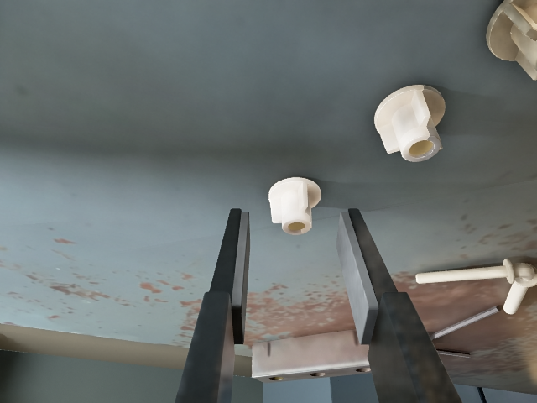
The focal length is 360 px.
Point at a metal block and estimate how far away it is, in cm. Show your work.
Pixel: (326, 358)
Edge pixels: (307, 335), (312, 378)
Size in the image = √((312 − 307)² + (378 − 335)²) = 43 px
Real size ≈ 3.9 cm
Depth = focal length × real size / size in the image = 360 × 3.9 / 43 = 32.7 cm
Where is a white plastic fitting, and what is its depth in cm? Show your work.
Pixel: (290, 204)
Edge pixels: (284, 230), (299, 178)
Size in the image = √((299 − 284)² + (230 − 178)²) = 54 px
Real size ≈ 2.4 cm
Depth = focal length × real size / size in the image = 360 × 2.4 / 54 = 16.0 cm
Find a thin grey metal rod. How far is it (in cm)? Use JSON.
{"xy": [492, 310], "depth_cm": 27.8}
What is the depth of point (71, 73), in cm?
11.8
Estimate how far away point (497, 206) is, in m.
0.177
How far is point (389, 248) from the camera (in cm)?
21.0
